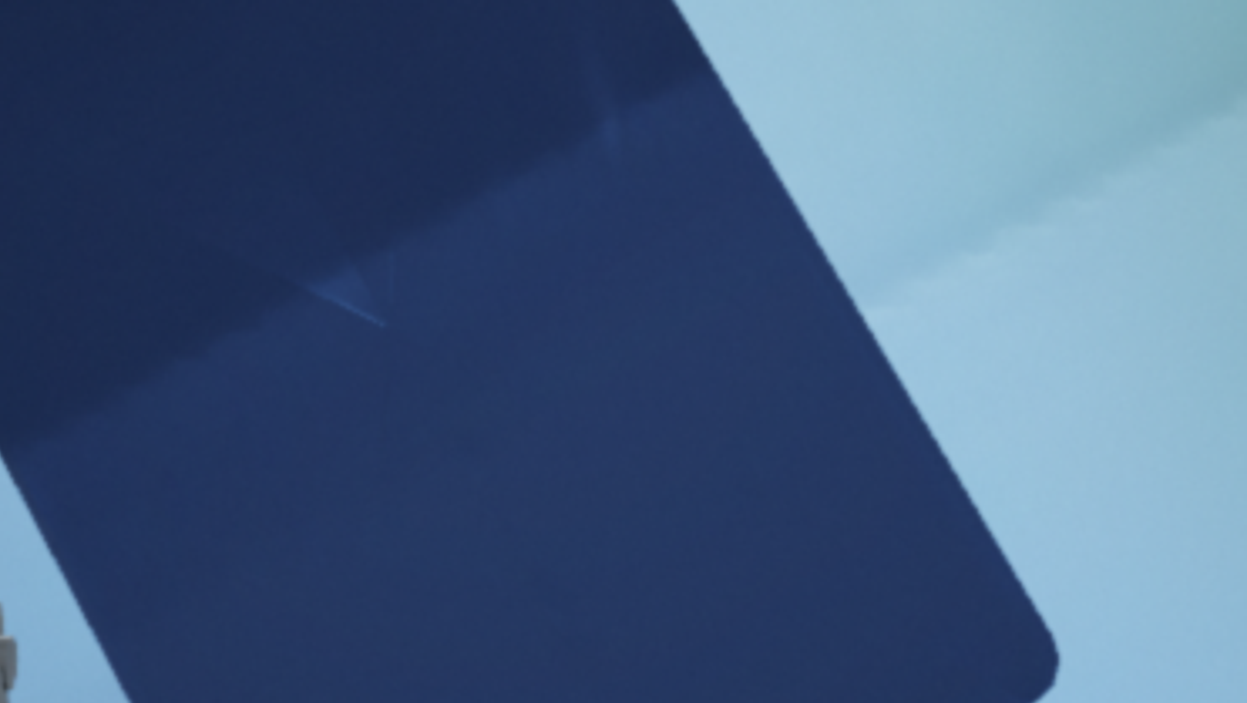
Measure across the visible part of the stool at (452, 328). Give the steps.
Physical size ≈ 21.4 cm
Opposite edges: (57, 564), (759, 146)
Apparent size = sqrt((759 - 57)^2 + (564 - 146)^2) = 817 px
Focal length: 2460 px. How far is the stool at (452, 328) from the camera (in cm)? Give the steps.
Distance from the camera = focal length * physical size / apparent size = 2460 * 21.4 / 817 = 64.4 cm
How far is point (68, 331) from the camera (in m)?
0.654
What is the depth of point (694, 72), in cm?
64.3
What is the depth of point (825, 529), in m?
0.625
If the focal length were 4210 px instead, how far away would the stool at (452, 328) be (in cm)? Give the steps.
Distance from the camera = focal length * physical size / apparent size = 4210 * 21.4 / 817 = 110.3 cm
